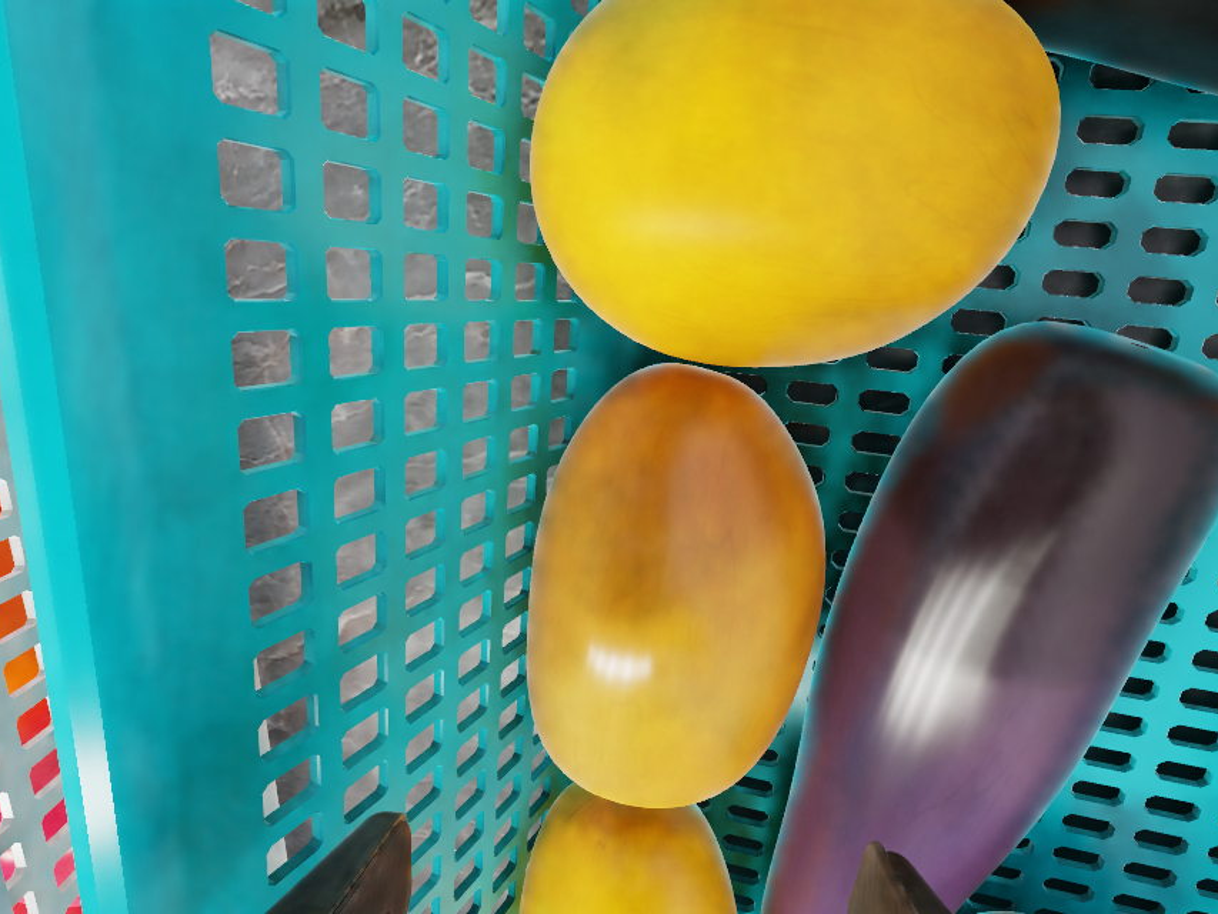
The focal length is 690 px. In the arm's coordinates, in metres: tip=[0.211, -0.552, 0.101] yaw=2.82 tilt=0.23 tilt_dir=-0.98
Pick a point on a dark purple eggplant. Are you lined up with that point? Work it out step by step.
Dark purple eggplant: pixel (1007, 559)
Spot straight below the gripper: (672, 721)
Offset right in the picture: about 0.050 m
Offset up in the picture: about 0.038 m
Picture right, in the arm's axes = (cos(yaw), sin(yaw)) = (cos(2.82), sin(2.82)) = (-0.949, 0.316)
Picture up, in the arm's axes = (-sin(yaw), cos(yaw)) = (-0.316, -0.949)
Move = offset right * picture right + offset up * picture up = 0.050 * (-0.949, 0.316) + 0.038 * (-0.316, -0.949) = (-0.059, -0.020) m
New position = tip + move = (0.211, -0.552) + (-0.059, -0.020) = (0.152, -0.572) m
Distance to move = sqrt((-0.059)^2 + (-0.020)^2) = 0.062 m
Lined up (within 0.02 m)? 0.062 >= 0.02, so no
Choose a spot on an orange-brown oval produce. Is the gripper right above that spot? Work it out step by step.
Orange-brown oval produce: pixel (693, 601)
Spot straight below the gripper: (672, 721)
Offset right in the picture: about 0.002 m
Offset up in the picture: about 0.023 m
Picture right, in the arm's axes = (cos(yaw), sin(yaw)) = (cos(2.82), sin(2.82)) = (-0.949, 0.316)
Picture up, in the arm's axes = (-sin(yaw), cos(yaw)) = (-0.316, -0.949)
Move = offset right * picture right + offset up * picture up = 0.002 * (-0.949, 0.316) + 0.023 * (-0.316, -0.949) = (-0.009, -0.021) m
New position = tip + move = (0.211, -0.552) + (-0.009, -0.021) = (0.202, -0.573) m
Distance to move = sqrt((-0.009)^2 + (-0.021)^2) = 0.023 m
Lined up (within 0.02 m)? 0.023 >= 0.02, so no
